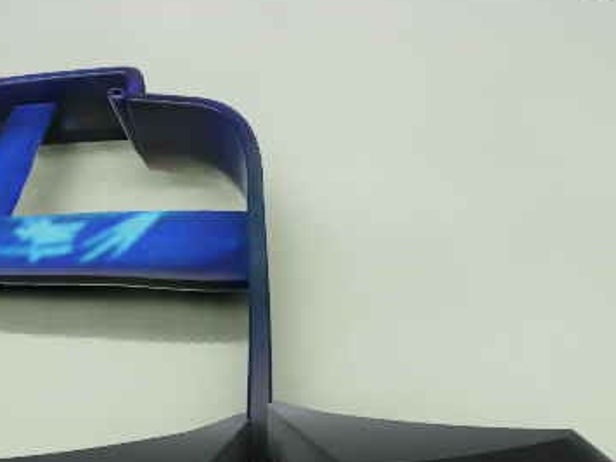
1. How far away from the viewer does the surface at (x=108, y=305) sit? Don't use digits.
one hundred thirty-three millimetres
2. distance from camera to the surface at (x=594, y=217)? Don't use digits.
one hundred seventy-four millimetres
3. How far are the surface at (x=594, y=217) and the surface at (x=582, y=130) from each other? Don't use digits.
sixty-two millimetres
4. Could you work out the distance between the surface at (x=92, y=96) and the surface at (x=108, y=305)? Don't use digits.
seventy-seven millimetres
5. How far is the surface at (x=485, y=21) to the surface at (x=19, y=429)? Don't use digits.
three hundred twenty-four millimetres
6. Find the distance between the surface at (x=582, y=130) and the camera. Don't use digits.
two hundred thirteen millimetres
7. Which of the surface at (x=485, y=21) and the surface at (x=19, y=429) is at the greater distance from the camera?
the surface at (x=485, y=21)
8. does the surface at (x=471, y=111) sit closer to the lens than the surface at (x=92, y=96) does
no
